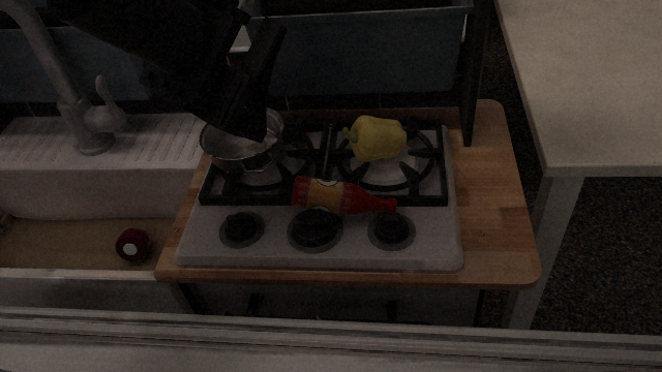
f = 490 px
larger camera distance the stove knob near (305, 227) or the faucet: The faucet.
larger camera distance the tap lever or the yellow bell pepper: The tap lever.
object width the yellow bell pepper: 6 centimeters.
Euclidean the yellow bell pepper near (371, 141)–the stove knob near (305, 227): 11 centimeters.
